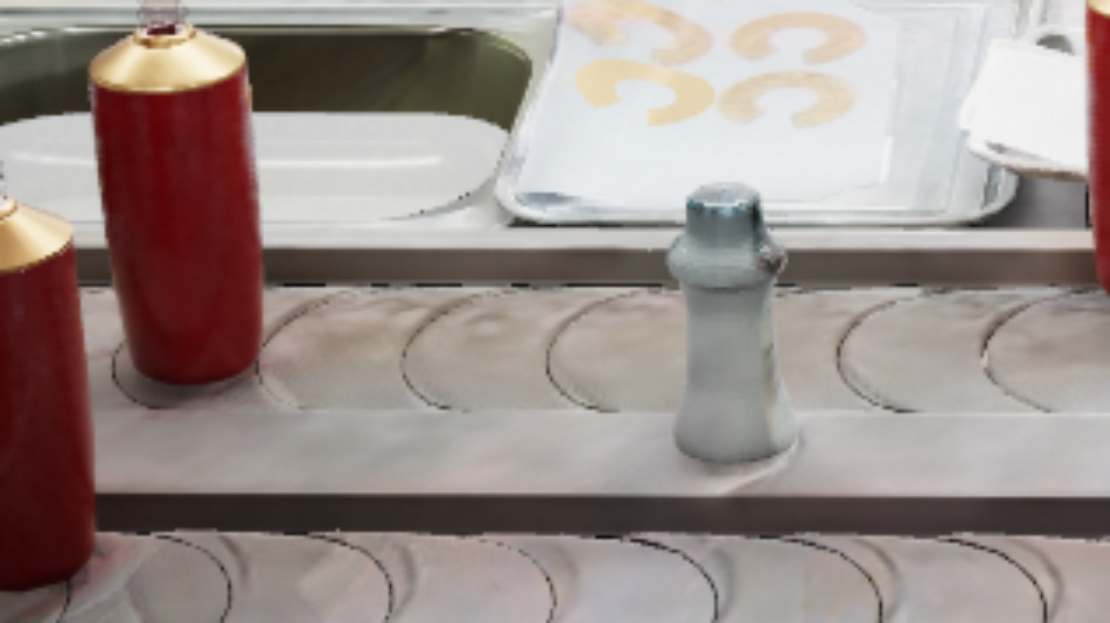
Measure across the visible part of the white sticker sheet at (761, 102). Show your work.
Real size: about 21.1 cm
Opposite edges: (543, 83), (888, 114)
Size in pixels = sqrt((888 - 543)^2 + (114 - 83)^2) = 346 px
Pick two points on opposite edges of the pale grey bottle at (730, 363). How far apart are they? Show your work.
Real size: about 11.4 cm
Opposite edges: (723, 242), (737, 465)
Size in pixels = sqrt((737 - 723)^2 + (465 - 242)^2) = 223 px
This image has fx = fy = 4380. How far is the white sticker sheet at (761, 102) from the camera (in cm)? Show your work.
Depth = focal length * real size / size in pixels = 4380 * 21.1 / 346 = 267.1 cm
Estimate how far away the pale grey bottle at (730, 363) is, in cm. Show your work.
Depth = focal length * real size / size in pixels = 4380 * 11.4 / 223 = 223.9 cm
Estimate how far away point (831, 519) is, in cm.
211.8
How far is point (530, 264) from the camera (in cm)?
240.4
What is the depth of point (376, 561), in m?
2.08
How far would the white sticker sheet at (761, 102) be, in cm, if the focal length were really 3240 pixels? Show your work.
Depth = focal length * real size / size in pixels = 3240 * 21.1 / 346 = 197.6 cm
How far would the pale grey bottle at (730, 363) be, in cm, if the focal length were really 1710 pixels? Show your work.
Depth = focal length * real size / size in pixels = 1710 * 11.4 / 223 = 87.4 cm
